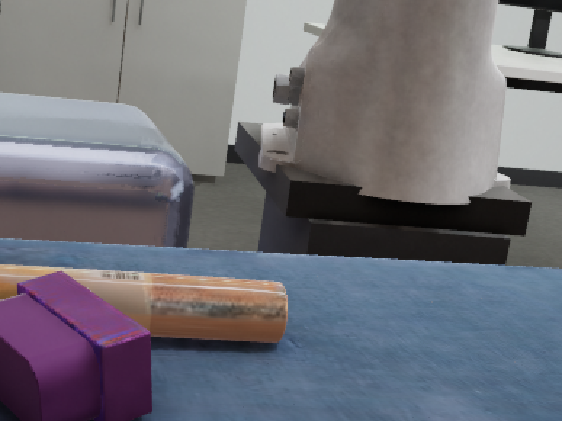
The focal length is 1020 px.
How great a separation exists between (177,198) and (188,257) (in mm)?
118

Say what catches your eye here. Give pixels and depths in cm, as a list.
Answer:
- purple block (45, 350): 33.5 cm

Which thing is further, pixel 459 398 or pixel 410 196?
pixel 410 196

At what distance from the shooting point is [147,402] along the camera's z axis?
1.160 ft

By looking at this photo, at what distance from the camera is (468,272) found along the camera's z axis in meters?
0.59

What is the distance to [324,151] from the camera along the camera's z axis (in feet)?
2.25

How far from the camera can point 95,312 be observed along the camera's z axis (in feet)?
1.18

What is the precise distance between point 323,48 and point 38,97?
0.770 feet

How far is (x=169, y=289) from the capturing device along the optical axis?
1.386 ft

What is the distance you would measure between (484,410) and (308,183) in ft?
0.92

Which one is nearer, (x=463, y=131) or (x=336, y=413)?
(x=336, y=413)

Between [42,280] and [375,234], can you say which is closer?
[42,280]

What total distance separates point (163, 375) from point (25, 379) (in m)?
0.07

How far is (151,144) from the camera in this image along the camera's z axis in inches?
26.40

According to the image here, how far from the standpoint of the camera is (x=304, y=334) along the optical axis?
459 mm

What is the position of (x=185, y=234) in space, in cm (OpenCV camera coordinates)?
(-6.3, 1.6, 67.3)

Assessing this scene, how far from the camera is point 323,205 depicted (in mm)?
668

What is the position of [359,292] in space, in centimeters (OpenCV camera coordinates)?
(4.0, 4.2, 52.9)
